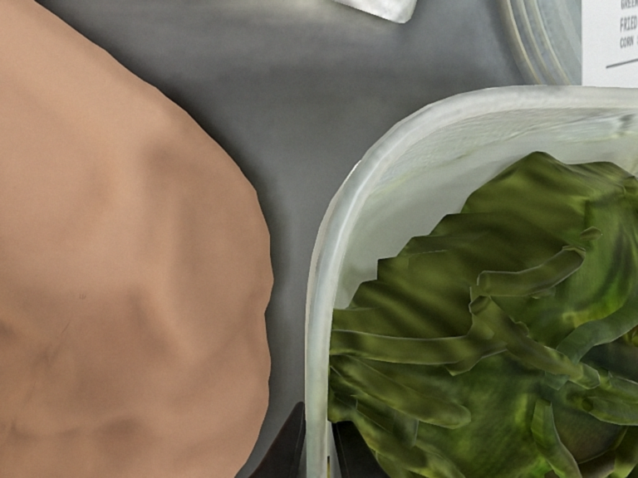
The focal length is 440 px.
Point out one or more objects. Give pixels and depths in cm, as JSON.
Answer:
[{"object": "green bean", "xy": [586, 336], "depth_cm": 9.1}]

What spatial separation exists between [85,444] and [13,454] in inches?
0.58

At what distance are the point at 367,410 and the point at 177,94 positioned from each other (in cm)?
9.0

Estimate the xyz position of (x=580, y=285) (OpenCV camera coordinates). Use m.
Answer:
(0.059, 0.010, 0.099)

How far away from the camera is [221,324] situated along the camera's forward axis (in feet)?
0.36

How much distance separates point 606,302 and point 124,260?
0.11 m

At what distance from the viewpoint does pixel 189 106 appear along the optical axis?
0.11m

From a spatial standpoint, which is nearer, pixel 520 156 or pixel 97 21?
pixel 97 21

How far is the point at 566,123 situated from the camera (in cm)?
10.7

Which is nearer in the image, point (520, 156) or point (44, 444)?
point (44, 444)

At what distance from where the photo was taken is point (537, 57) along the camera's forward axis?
0.467 feet

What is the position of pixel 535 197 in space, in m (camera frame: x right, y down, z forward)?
(0.055, -0.010, 0.112)

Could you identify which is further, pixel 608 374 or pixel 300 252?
pixel 300 252

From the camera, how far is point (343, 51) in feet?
0.42

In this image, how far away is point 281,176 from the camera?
12.6cm

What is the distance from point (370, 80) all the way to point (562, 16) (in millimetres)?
60

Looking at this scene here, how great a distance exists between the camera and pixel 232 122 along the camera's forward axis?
0.386ft

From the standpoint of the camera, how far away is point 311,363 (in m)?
0.08
